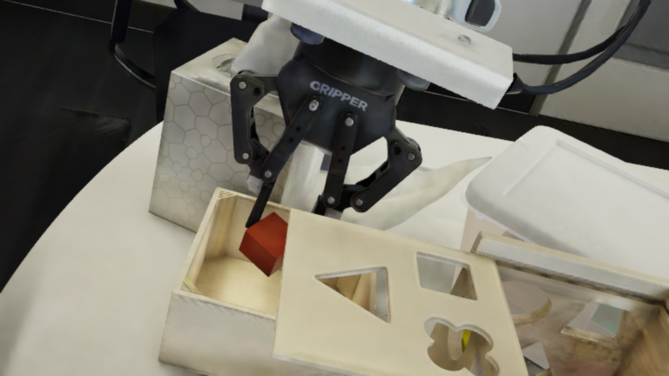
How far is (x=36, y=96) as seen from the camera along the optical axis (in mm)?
2221

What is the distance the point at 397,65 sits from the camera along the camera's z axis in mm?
375

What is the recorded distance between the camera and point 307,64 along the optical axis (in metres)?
0.461

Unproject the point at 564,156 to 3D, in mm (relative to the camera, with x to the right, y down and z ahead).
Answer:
(210, -29, 660)

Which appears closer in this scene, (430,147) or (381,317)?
(381,317)

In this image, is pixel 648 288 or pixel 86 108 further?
pixel 86 108

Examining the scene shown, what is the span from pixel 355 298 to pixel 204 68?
216 mm

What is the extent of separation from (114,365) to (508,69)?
30.5cm

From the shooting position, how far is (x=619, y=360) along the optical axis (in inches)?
19.47

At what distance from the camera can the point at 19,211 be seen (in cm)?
174.2

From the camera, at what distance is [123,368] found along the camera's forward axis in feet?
1.533

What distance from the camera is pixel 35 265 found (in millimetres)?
525

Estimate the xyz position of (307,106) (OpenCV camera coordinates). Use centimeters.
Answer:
(-1.7, -5.2, 46.4)

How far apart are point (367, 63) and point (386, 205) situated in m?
0.193

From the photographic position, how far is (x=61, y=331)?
1.572ft

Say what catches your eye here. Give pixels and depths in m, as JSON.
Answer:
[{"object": "wooden shape sorter cube", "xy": [340, 326], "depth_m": 0.360}]

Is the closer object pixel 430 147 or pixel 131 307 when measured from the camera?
pixel 131 307

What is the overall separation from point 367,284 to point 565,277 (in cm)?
13.9
